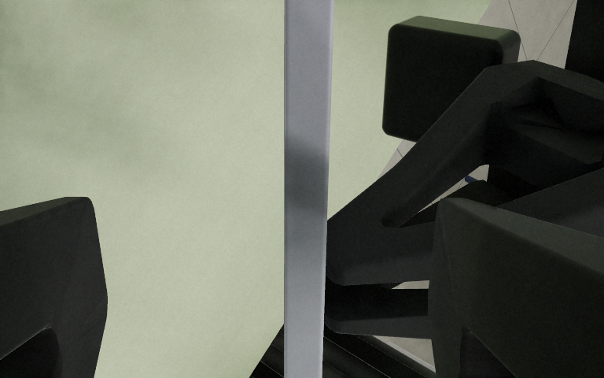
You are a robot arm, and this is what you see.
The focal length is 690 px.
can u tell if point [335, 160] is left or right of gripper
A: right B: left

A

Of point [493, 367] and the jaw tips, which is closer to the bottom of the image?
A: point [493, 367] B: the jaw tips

A

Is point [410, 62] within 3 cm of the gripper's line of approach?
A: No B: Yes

A

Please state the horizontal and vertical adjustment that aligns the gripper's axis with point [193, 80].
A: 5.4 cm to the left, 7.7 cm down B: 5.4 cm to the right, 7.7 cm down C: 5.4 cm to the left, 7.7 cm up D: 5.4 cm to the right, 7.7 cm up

A

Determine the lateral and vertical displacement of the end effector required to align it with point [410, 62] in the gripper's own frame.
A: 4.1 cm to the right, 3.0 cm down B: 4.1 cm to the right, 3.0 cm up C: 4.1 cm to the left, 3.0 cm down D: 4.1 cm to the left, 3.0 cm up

A

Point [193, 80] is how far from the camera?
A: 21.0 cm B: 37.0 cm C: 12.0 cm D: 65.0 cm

B

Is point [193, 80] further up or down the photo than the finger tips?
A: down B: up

B

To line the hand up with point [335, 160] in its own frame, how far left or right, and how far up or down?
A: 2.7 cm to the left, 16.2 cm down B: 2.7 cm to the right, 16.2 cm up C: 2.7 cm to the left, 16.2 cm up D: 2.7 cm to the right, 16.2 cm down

D

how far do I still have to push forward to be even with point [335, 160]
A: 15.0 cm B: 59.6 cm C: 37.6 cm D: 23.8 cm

C

